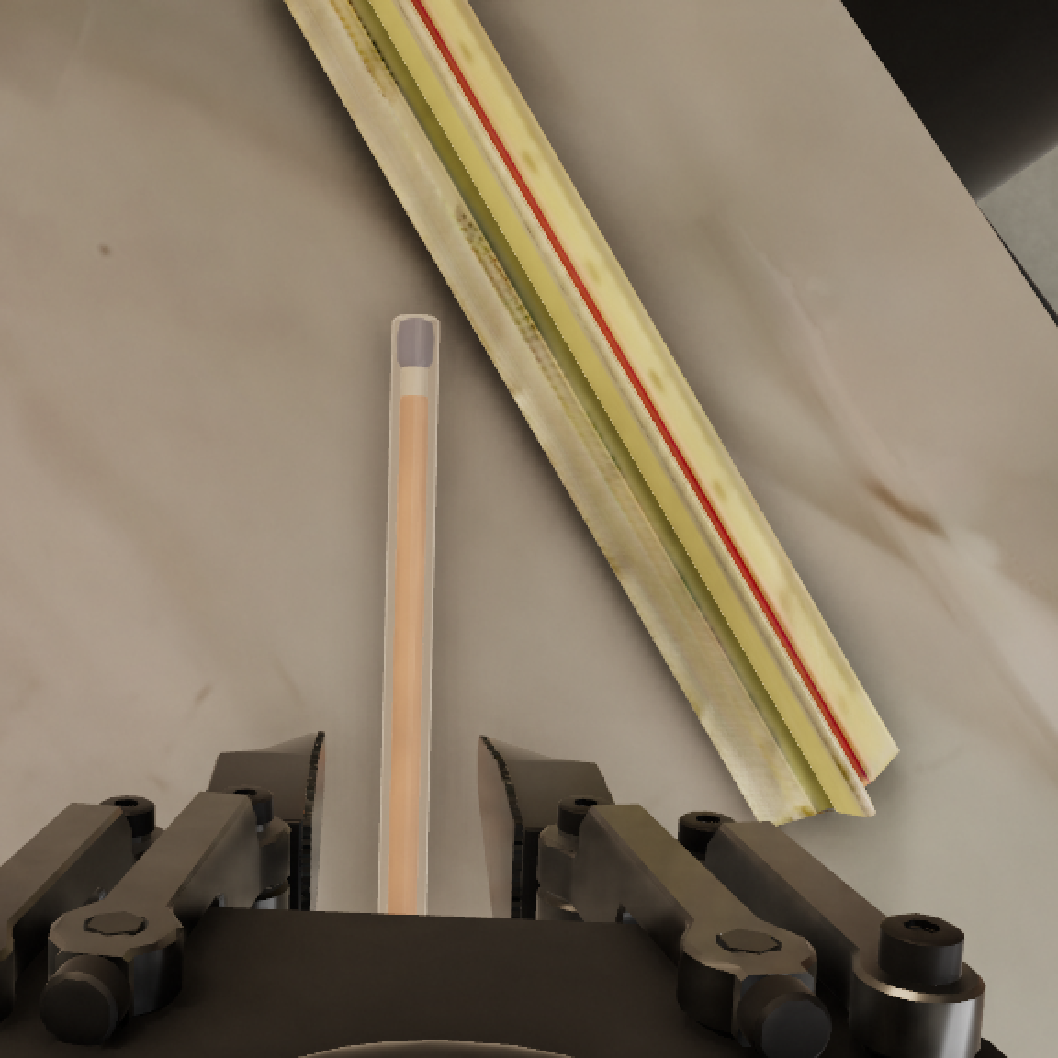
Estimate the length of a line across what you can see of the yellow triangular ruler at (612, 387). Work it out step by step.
Actual size ≈ 2.5 cm
Edge pixels: (534, 433), (671, 354)
Apparent size = √((671 − 534)² + (433 − 354)²) = 158 px
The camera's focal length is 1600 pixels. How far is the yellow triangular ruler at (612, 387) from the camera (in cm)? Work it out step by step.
Distance from the camera = focal length × actual size / apparent size = 1600 × 2.5 / 158 = 25.3 cm
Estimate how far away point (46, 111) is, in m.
0.269
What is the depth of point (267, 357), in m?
0.267
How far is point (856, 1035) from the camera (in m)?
0.127
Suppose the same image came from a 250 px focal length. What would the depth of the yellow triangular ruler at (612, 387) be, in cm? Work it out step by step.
Distance from the camera = focal length × actual size / apparent size = 250 × 2.5 / 158 = 4.0 cm
